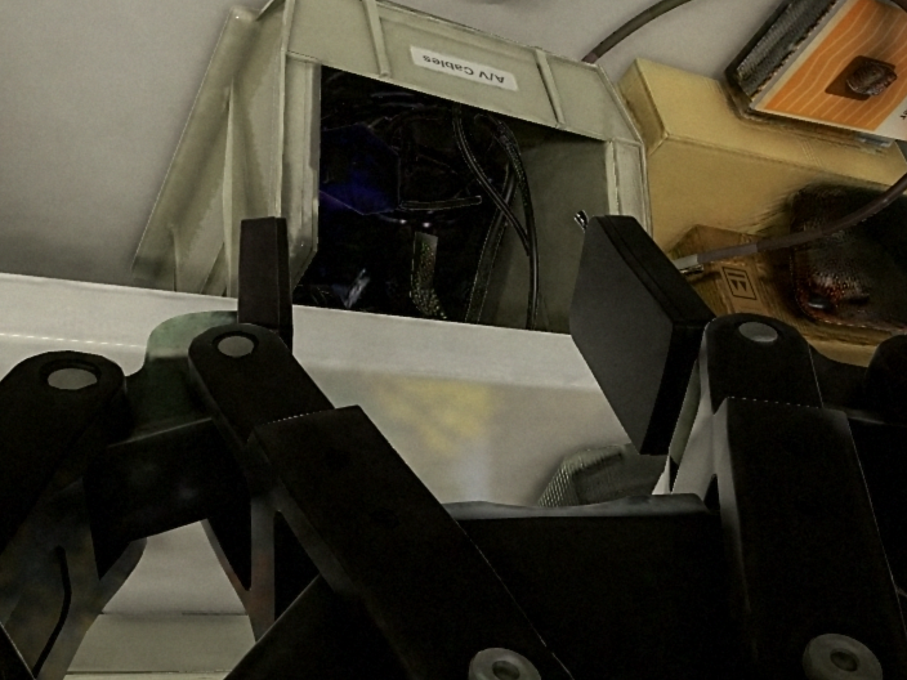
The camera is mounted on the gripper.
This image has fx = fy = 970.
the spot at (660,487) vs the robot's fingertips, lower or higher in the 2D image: Lower.
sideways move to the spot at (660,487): Right: 8.9 cm.
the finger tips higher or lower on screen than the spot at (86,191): Lower.
